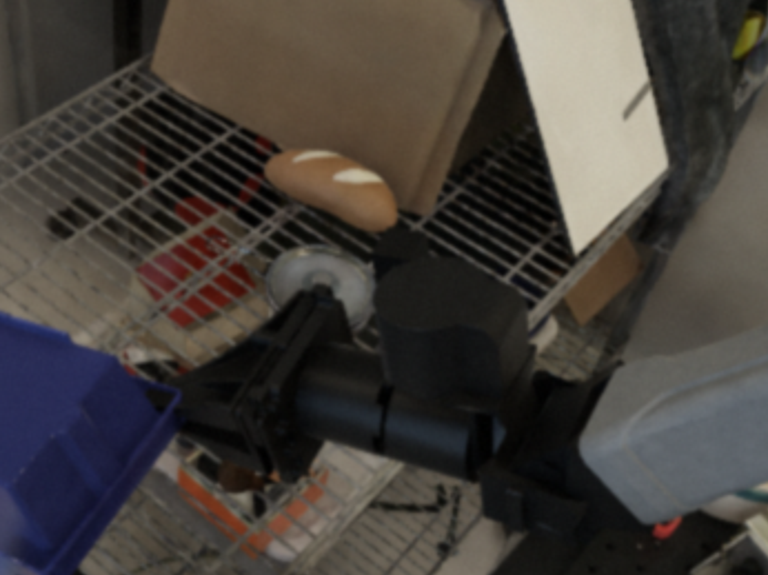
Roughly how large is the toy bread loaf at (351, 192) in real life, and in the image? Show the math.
Actual span ≈ 13.8 cm
Edges: (273, 156), (396, 213)
Apparent span = √((396 - 273)² + (213 - 156)²) = 136 px
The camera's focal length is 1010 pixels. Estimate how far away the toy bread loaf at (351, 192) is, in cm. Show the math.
Distance = focal length × actual span / apparent span = 1010 × 13.8 / 136 = 102.5 cm
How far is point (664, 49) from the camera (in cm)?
104.1
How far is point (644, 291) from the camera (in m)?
1.621
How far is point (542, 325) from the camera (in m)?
1.442
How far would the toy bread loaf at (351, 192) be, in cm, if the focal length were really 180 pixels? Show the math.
Distance = focal length × actual span / apparent span = 180 × 13.8 / 136 = 18.3 cm
